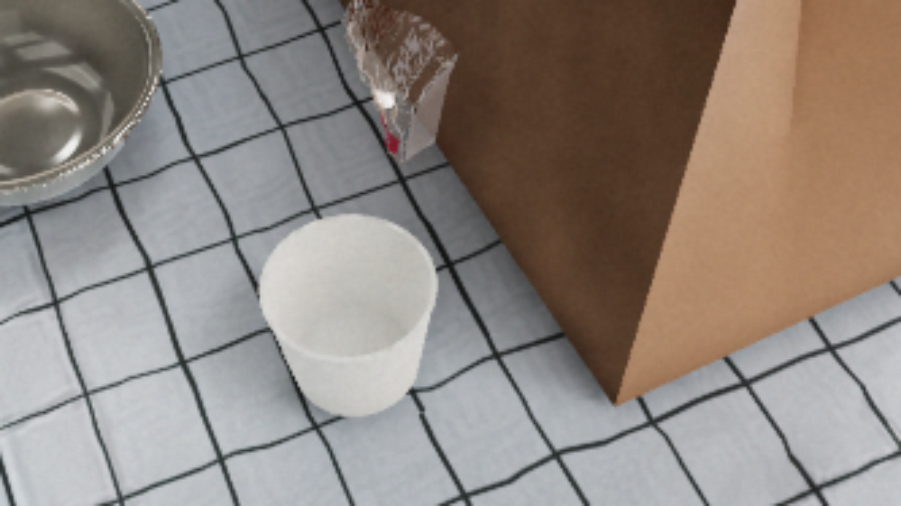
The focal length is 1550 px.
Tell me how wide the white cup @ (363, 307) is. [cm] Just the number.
6.1

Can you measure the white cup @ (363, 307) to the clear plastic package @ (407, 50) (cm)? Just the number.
11.1

